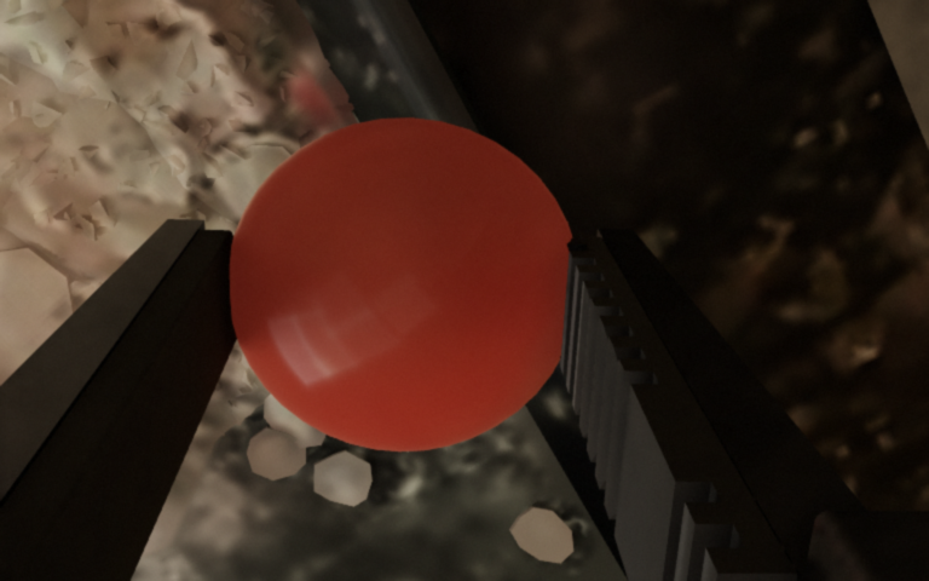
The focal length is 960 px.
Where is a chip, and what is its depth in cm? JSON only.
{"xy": [263, 452], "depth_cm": 20.0}
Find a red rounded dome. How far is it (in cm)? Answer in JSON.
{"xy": [350, 292], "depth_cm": 8.5}
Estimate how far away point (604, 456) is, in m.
0.073
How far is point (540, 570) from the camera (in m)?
0.216
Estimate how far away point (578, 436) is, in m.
0.197
